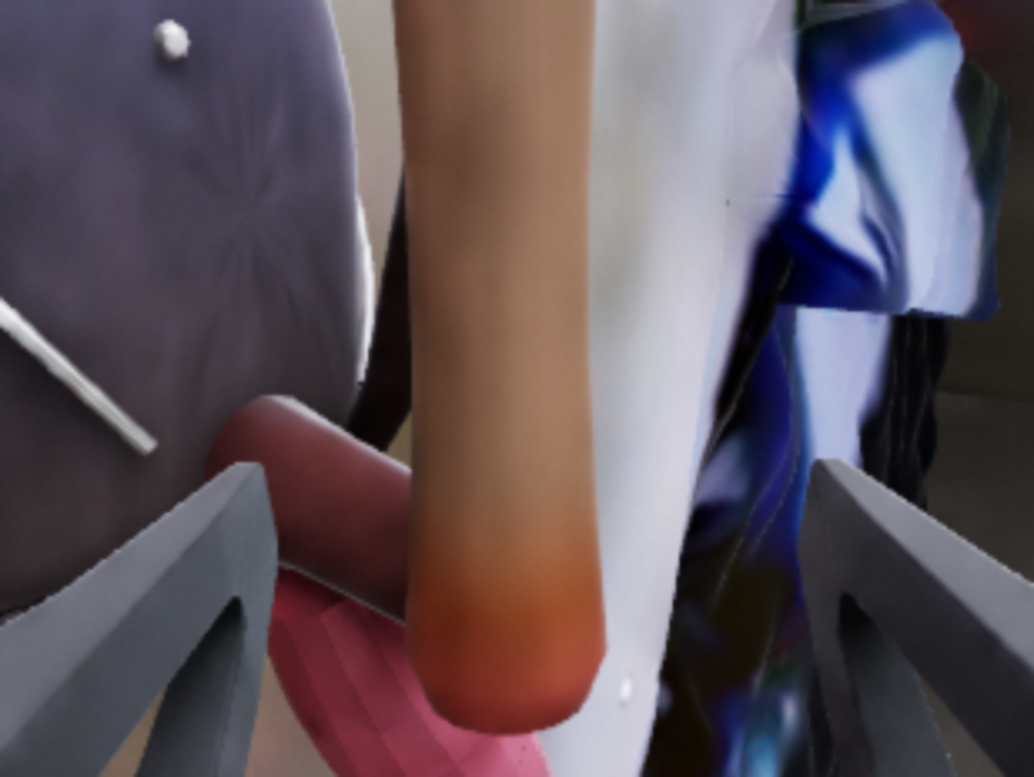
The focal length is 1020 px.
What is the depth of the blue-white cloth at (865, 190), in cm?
70.0
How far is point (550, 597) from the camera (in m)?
0.175
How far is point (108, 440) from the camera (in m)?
0.194
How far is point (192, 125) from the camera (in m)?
0.198
